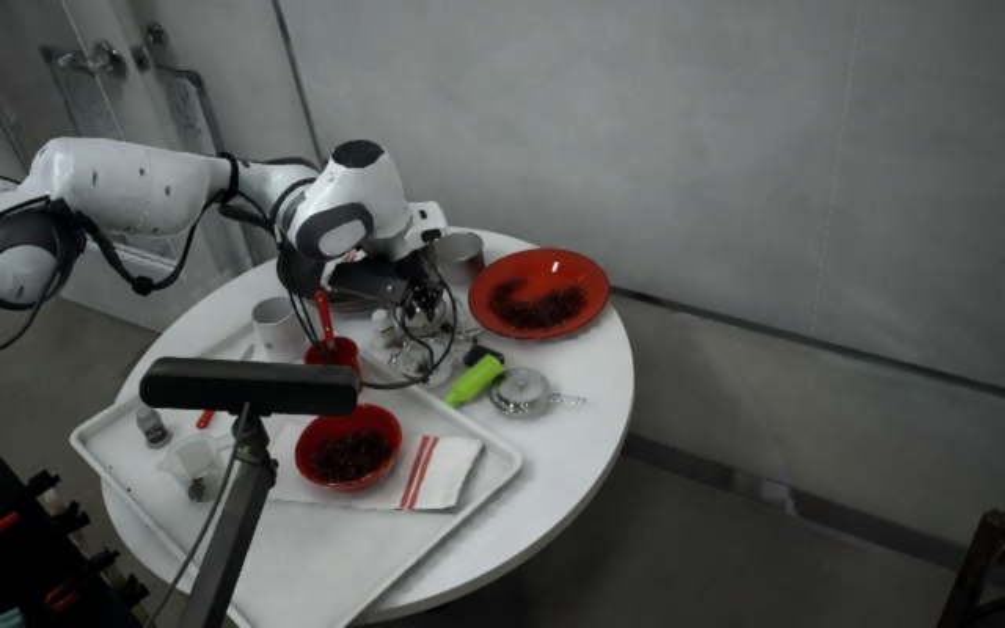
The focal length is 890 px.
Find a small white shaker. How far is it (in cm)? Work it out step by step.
Location: (383, 319)
Opposite edges: (380, 309), (389, 349)
Size in pixels = √((389 − 380)² + (349 − 309)²) = 41 px
Actual size ≈ 7.7 cm
Distance from the camera = focal length × actual size / size in pixels = 890 × 7.7 / 41 = 167.1 cm
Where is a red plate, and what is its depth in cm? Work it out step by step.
Location: (539, 272)
Opposite edges: (467, 294), (608, 294)
Size in pixels = 608 − 467 = 141 px
Actual size ≈ 25.9 cm
Distance from the camera = focal length × actual size / size in pixels = 890 × 25.9 / 141 = 163.5 cm
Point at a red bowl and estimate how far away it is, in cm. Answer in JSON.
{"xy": [308, 438], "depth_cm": 137.9}
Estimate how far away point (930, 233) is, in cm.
146.0
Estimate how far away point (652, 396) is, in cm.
207.2
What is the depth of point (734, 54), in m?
1.44
